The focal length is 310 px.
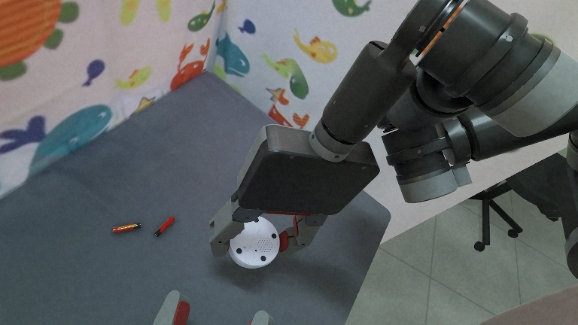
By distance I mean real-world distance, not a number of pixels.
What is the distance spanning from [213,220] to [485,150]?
38.4 cm

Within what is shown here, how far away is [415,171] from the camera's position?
429mm

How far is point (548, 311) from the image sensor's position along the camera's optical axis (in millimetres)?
291

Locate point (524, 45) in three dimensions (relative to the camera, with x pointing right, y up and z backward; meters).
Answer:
(0.154, 0.077, -0.205)

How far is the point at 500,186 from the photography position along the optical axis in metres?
1.873

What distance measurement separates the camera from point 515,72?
20.6 centimetres

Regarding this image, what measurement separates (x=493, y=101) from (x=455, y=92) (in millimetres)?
25

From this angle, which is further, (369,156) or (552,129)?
(552,129)

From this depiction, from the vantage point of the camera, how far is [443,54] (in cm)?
21.8

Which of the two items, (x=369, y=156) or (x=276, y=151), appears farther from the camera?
(x=369, y=156)

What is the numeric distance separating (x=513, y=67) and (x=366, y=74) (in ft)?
0.323

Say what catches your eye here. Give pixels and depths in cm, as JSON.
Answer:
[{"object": "white battery compartment cover", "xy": [247, 241], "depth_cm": 50.6}]

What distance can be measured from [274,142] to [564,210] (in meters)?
0.361

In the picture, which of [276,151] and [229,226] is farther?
[229,226]

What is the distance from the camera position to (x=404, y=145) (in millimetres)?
430

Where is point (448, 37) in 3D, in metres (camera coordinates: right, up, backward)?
(0.107, 0.085, -0.212)

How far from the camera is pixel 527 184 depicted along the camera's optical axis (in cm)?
155.7

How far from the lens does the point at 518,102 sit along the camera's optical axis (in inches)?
8.29
